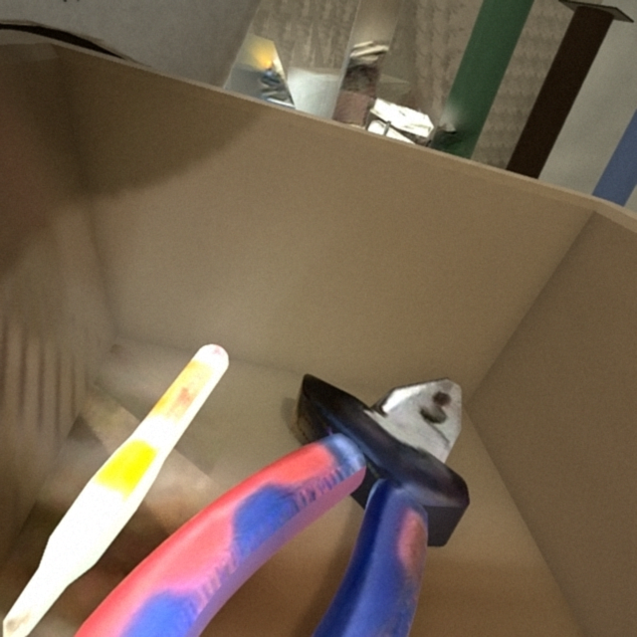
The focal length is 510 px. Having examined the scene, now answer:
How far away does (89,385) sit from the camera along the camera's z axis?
7.51 inches

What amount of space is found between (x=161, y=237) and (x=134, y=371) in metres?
0.06

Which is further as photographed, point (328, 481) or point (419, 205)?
point (419, 205)

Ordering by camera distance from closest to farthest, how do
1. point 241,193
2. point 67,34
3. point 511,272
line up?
1. point 241,193
2. point 511,272
3. point 67,34

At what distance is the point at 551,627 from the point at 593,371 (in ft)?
0.31

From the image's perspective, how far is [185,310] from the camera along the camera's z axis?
0.23 meters

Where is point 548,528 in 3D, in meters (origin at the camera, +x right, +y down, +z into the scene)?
(0.083, 0.076, 0.184)

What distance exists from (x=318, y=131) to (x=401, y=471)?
149 mm

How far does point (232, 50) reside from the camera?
1.290 ft

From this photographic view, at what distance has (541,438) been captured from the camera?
8.10 inches

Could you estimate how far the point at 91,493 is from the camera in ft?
0.45

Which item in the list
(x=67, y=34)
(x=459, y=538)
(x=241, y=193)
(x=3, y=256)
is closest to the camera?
(x=3, y=256)

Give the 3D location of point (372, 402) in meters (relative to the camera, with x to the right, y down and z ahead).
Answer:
(0.025, 0.039, 0.234)

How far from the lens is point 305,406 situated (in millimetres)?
190

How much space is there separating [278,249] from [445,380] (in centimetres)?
9.8

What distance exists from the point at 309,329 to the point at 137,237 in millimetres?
86

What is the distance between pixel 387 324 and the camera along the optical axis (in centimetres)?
24.2

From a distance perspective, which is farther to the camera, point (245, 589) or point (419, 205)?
point (419, 205)

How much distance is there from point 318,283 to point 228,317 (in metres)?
0.04

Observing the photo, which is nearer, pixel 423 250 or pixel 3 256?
pixel 3 256

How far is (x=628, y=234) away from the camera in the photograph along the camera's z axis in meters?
0.23

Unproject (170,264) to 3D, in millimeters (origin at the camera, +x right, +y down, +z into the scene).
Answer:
(-65, -24, 224)

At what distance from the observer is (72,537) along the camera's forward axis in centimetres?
12.5
